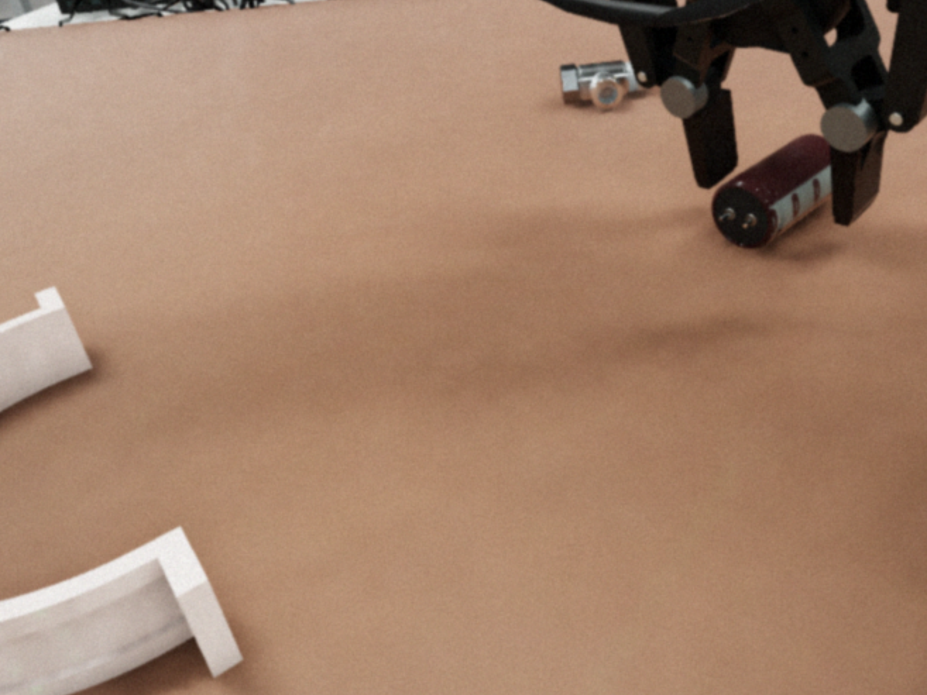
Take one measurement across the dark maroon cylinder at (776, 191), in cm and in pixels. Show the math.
True size ≈ 2.9 cm
Endpoints: (757, 162), (795, 221)
Size in the image = sqrt((795 - 757)^2 + (221 - 162)^2) = 70 px
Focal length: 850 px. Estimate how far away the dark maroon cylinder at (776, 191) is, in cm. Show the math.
Depth = focal length * true size / size in the image = 850 * 2.9 / 70 = 35.2 cm
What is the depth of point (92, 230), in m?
0.452
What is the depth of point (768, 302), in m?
0.315
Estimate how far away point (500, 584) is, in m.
0.217
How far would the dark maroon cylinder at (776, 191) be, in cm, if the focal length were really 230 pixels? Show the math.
Depth = focal length * true size / size in the image = 230 * 2.9 / 70 = 9.5 cm
